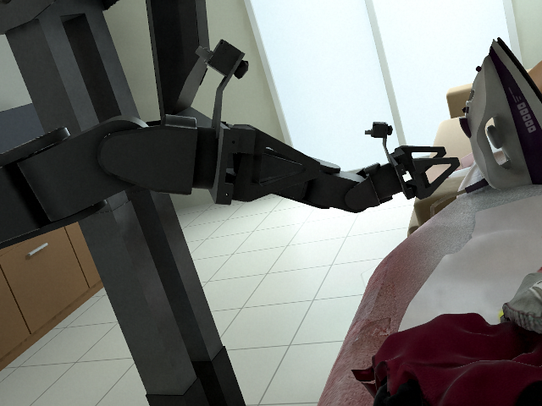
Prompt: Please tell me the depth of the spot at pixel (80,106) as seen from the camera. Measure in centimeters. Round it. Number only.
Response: 84

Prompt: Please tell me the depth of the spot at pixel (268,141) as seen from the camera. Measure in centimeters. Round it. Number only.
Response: 52

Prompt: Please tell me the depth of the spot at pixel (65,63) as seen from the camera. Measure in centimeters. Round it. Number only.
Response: 83

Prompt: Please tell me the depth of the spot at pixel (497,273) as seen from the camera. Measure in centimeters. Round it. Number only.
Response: 72

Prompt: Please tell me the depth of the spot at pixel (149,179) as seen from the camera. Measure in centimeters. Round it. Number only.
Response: 49

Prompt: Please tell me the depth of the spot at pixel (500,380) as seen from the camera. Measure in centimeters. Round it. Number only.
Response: 29

